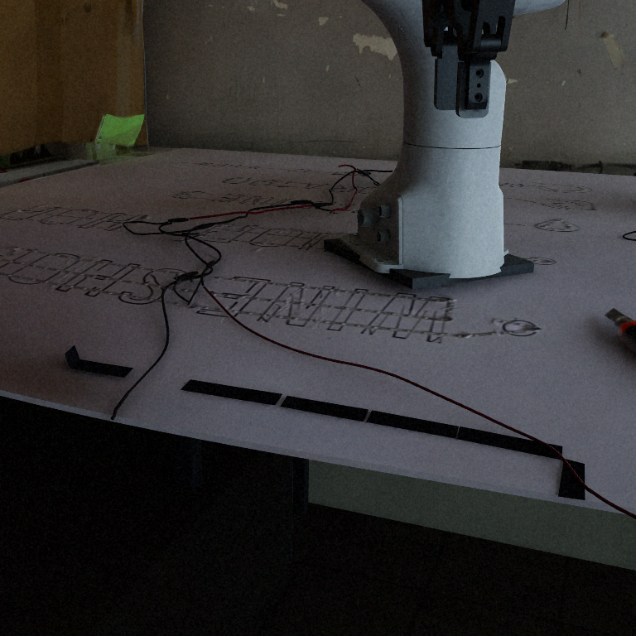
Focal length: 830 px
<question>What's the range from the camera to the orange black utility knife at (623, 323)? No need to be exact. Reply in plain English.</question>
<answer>Somewhere near 80 cm.</answer>
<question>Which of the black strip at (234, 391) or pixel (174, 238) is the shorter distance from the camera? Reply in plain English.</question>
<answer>The black strip at (234, 391) is nearer.</answer>
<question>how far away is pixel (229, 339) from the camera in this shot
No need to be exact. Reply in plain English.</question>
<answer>Maybe 85 cm.</answer>
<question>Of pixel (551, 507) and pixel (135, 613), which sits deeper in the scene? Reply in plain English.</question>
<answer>Pixel (551, 507) is more distant.</answer>
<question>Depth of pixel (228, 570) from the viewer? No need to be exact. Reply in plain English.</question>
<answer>165 cm or so.</answer>
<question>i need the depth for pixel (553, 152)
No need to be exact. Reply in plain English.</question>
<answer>180 cm.</answer>
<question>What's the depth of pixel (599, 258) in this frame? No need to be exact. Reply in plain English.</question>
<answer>Its depth is about 104 cm.</answer>
